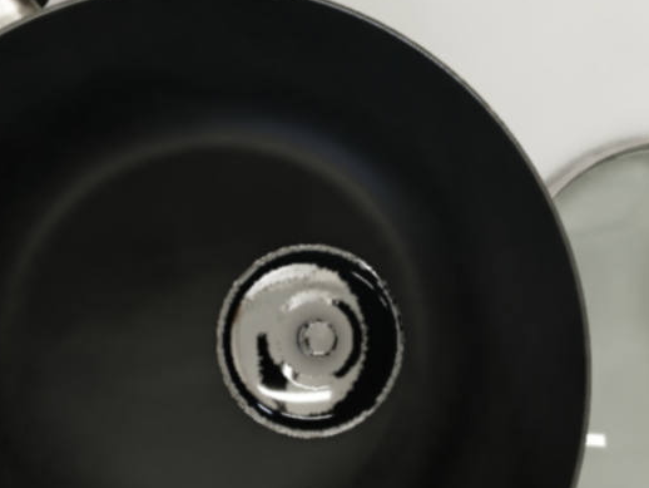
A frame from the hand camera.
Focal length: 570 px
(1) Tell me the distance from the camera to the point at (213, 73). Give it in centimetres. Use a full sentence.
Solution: The estimated depth of the point at (213, 73) from the camera is 25.3 cm.
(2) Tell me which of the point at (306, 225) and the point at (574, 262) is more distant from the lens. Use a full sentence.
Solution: Comparing the point at (306, 225) with the point at (574, 262), the object at greater depth is the point at (306, 225).
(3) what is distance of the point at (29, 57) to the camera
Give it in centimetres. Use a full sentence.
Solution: Along the camera's viewing axis, the point at (29, 57) is 19.2 cm out.
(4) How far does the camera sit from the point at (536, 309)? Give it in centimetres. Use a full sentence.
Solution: The depth of the point at (536, 309) is 22.3 cm.
